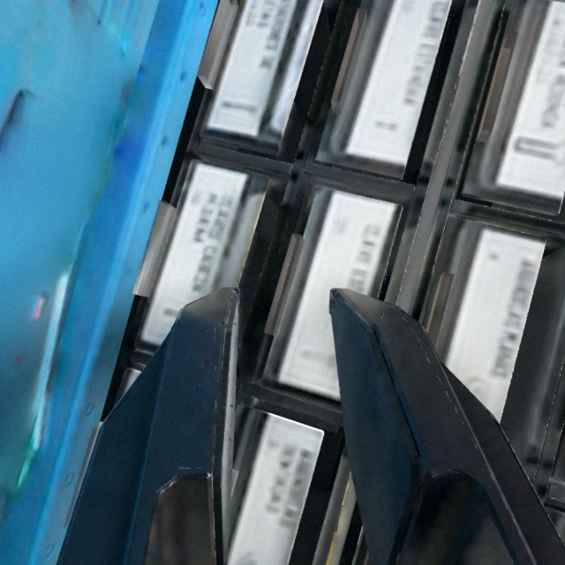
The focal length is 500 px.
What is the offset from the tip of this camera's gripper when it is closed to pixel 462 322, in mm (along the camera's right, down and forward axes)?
(37, 5, 3)

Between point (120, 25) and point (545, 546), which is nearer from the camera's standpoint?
point (545, 546)

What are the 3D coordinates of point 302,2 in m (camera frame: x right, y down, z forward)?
(0.005, -0.067, 0.121)

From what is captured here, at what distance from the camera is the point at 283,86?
119 millimetres

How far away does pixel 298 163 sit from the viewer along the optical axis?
0.385ft

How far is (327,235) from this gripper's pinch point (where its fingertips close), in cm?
1.9

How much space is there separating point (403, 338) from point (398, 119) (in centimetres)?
6.2

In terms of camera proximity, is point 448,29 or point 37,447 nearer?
point 37,447

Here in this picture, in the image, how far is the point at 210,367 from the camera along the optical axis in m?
0.064

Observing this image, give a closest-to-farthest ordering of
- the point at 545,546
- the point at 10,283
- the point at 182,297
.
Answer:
the point at 545,546, the point at 10,283, the point at 182,297

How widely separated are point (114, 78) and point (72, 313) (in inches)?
1.97

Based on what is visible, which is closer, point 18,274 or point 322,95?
point 18,274

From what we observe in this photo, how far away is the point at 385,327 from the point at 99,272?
64 millimetres

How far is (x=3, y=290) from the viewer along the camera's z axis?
89 mm

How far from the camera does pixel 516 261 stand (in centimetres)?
10.6

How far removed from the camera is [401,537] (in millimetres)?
60

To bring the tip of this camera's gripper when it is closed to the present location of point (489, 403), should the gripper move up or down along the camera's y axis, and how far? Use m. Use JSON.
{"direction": "down", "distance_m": 0.022}

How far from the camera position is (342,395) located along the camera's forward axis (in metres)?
0.091

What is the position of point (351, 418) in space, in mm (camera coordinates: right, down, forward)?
(12, 23, 84)

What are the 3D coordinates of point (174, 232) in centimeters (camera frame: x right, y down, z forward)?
(-2.6, -1.2, 12.0)

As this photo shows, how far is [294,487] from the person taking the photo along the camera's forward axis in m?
0.108

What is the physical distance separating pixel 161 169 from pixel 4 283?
41 mm

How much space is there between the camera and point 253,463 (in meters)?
0.110

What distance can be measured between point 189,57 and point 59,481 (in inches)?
3.73

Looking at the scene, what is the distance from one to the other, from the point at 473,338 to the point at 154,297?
0.072 metres

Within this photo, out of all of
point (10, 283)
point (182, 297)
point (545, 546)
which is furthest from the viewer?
point (182, 297)

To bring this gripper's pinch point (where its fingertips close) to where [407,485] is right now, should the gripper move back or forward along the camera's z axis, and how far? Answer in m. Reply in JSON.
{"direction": "back", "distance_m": 0.048}
